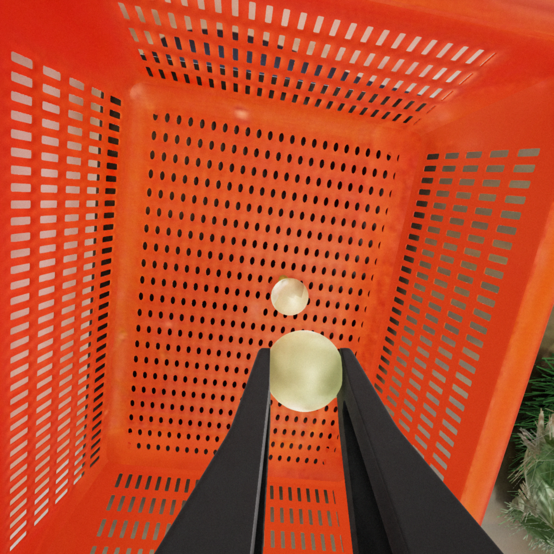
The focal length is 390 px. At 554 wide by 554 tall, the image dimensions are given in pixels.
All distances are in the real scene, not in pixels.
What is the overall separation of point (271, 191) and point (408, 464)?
20.2cm

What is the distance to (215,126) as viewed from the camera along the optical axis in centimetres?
24.2

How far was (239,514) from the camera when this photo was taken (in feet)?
0.227

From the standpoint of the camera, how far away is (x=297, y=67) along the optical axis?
189 mm

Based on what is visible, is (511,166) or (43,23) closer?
(43,23)

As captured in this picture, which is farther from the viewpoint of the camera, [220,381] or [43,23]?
[220,381]

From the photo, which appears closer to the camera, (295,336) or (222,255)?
(295,336)

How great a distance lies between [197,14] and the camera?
0.526 ft

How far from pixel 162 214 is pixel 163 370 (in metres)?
0.108

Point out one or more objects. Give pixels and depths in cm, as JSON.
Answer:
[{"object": "green wreath", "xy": [541, 456], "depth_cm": 29.1}, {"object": "gold ornament ball", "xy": [307, 371], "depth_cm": 10.7}, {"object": "red plastic basket", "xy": [515, 90], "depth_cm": 17.7}]

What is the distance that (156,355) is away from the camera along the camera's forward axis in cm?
26.6

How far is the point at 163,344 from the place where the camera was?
10.42 inches

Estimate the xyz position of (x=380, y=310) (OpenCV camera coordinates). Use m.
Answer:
(0.072, 0.023, 0.268)

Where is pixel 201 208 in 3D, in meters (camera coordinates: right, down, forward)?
(-0.048, -0.044, 0.245)

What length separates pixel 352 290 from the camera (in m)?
0.266

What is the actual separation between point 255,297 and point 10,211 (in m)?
0.145

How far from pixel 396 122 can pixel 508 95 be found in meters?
0.064

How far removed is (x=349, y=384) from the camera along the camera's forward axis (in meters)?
0.103
